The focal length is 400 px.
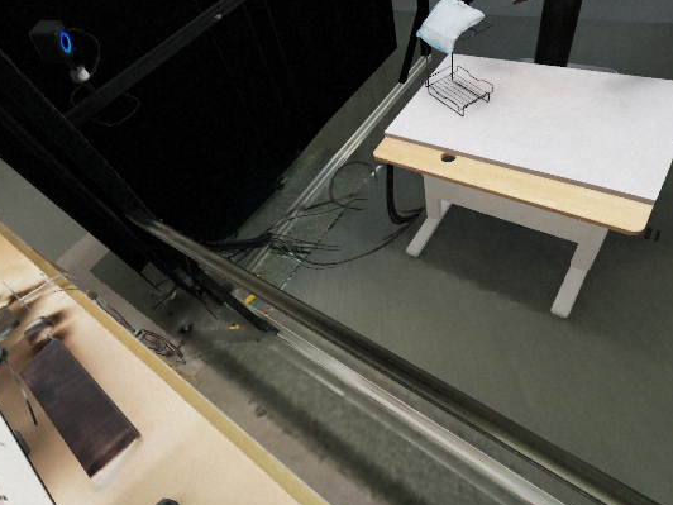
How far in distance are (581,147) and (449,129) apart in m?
0.386

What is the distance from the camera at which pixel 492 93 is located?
137.8cm

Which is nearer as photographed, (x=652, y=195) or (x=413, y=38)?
(x=652, y=195)

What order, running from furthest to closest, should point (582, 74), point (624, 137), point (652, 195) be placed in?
point (582, 74)
point (624, 137)
point (652, 195)

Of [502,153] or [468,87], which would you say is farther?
[468,87]

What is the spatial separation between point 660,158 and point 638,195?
14.9 centimetres

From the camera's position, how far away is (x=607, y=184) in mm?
1064

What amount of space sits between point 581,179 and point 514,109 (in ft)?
1.163

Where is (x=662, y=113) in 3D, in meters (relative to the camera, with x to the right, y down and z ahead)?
(0.945, -0.403, 1.153)

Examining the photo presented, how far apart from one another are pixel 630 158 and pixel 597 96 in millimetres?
282

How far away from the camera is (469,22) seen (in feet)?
3.696

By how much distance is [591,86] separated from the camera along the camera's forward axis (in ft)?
4.202

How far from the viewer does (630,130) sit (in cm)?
114.4

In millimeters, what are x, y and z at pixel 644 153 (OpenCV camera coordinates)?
(843, -270, 1090)

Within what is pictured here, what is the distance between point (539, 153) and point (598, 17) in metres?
2.059

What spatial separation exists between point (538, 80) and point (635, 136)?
14.91 inches

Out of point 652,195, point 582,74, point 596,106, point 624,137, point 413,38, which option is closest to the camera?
point 652,195

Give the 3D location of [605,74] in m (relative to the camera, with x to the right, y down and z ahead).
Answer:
(0.884, -0.584, 1.298)

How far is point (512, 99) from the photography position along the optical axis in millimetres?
1335

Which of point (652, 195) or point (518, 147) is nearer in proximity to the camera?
point (652, 195)

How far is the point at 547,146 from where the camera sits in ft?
3.892

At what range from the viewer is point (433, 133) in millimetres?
1335

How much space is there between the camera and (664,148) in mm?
1084
